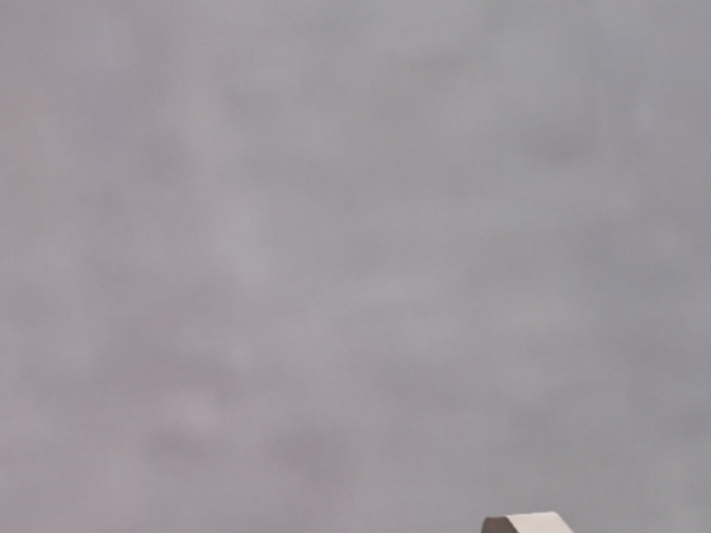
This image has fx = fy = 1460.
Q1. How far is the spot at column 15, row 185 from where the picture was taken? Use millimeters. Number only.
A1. 214

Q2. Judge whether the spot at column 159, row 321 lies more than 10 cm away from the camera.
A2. yes

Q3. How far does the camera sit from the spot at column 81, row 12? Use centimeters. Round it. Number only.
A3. 21

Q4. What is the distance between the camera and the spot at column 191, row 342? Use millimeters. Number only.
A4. 221

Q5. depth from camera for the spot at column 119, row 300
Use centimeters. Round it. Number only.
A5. 22

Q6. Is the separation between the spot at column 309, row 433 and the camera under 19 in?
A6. yes

